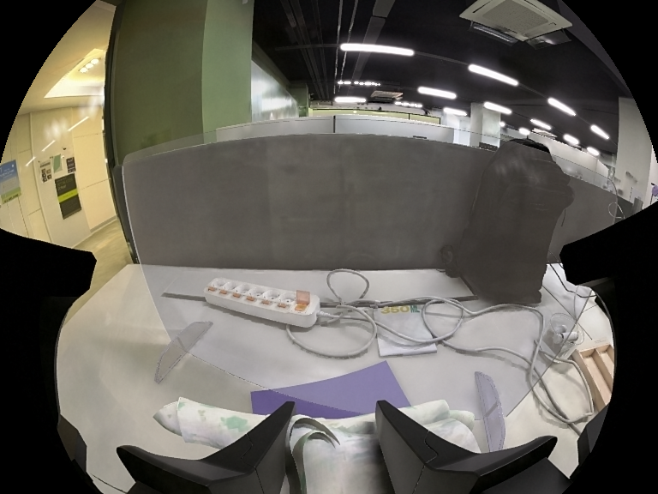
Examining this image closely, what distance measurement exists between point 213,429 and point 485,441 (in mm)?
411

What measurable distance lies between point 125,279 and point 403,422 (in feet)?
3.15

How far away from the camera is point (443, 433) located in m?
0.08

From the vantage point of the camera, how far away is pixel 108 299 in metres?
0.51

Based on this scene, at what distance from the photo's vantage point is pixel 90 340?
35.5cm

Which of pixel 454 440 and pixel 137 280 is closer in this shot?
pixel 454 440

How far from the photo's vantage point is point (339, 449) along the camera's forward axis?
7.2cm

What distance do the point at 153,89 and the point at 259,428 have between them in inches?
78.08

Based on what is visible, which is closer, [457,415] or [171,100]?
[457,415]

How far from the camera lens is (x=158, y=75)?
1023 millimetres

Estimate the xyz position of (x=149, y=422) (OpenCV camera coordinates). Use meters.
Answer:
(-0.317, 0.309, 0.241)

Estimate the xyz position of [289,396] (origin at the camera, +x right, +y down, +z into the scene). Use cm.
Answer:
(-6.9, 25.7, 34.2)

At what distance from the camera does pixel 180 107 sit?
1.15 m

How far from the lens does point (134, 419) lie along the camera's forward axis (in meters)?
0.23

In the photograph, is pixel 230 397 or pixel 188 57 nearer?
pixel 230 397

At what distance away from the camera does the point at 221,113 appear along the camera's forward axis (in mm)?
1442

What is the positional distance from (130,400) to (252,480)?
0.49m

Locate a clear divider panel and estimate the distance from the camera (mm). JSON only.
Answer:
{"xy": [300, 298], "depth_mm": 250}
